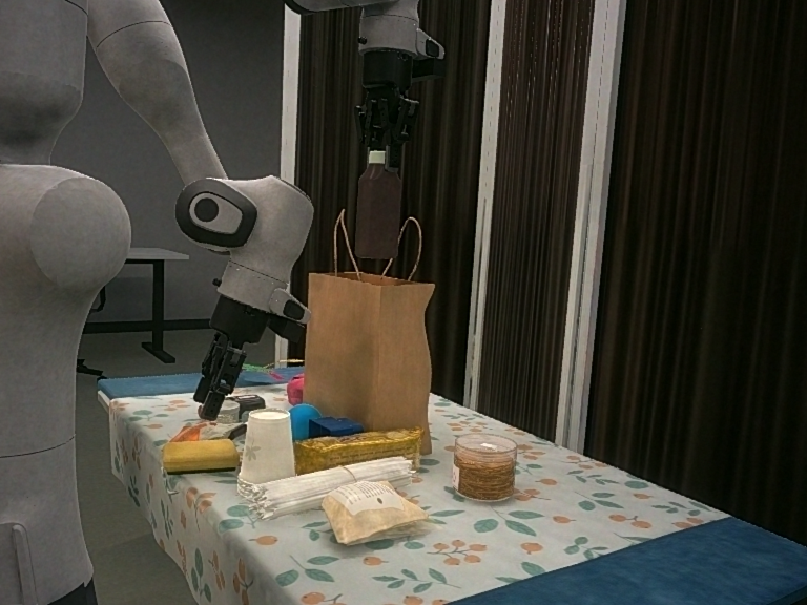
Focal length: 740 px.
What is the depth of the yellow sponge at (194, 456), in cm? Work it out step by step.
True size ≈ 10.0 cm
Edge pixels: (163, 459), (239, 454)
Size in the image = √((239 - 163)² + (459 - 454)²) = 76 px
Depth = focal length × true size / size in the image = 740 × 10.0 / 76 = 97.4 cm
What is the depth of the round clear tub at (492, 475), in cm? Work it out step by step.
True size ≈ 8.2 cm
Edge pixels: (453, 475), (514, 480)
Size in the image = √((514 - 453)² + (480 - 475)²) = 61 px
Depth = focal length × true size / size in the image = 740 × 8.2 / 61 = 99.5 cm
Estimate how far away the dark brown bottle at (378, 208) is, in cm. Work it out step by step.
True size ≈ 14.3 cm
Edge pixels: (376, 258), (381, 162)
Size in the image = √((381 - 376)² + (258 - 162)²) = 96 px
Depth = focal length × true size / size in the image = 740 × 14.3 / 96 = 110.2 cm
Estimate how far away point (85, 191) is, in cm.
58.6
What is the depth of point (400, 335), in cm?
108.7
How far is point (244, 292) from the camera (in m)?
0.99
